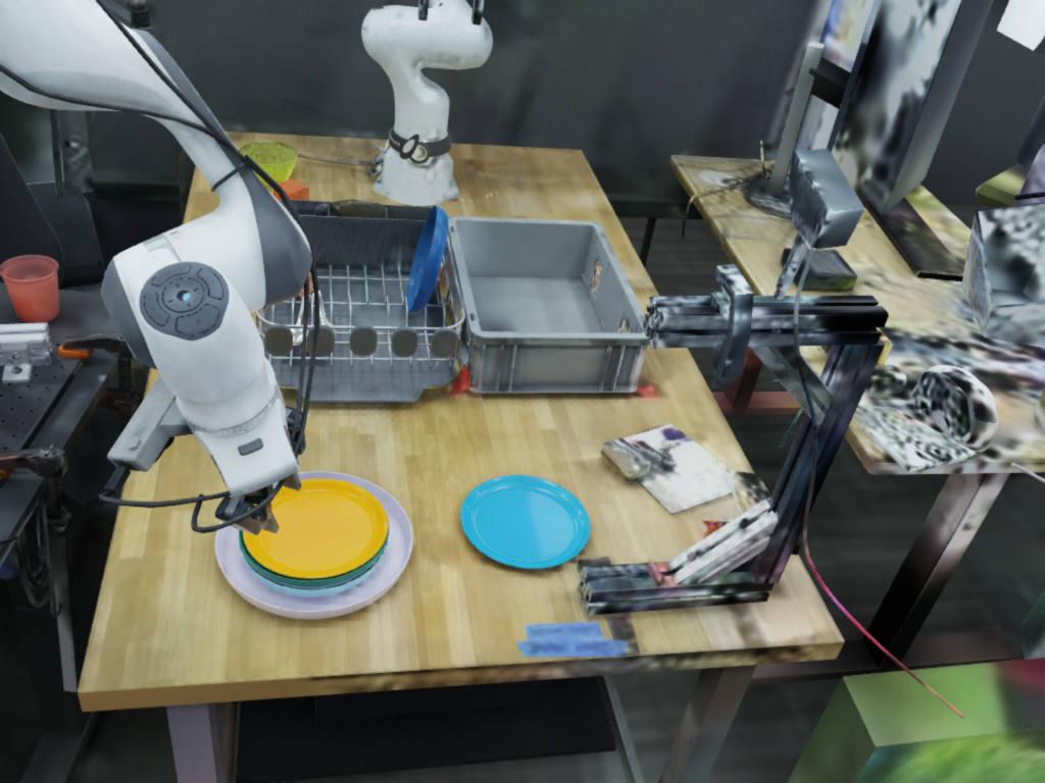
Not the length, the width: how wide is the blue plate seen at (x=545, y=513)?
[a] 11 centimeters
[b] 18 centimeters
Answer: b
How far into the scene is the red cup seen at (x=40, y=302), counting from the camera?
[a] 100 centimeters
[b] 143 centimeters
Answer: b
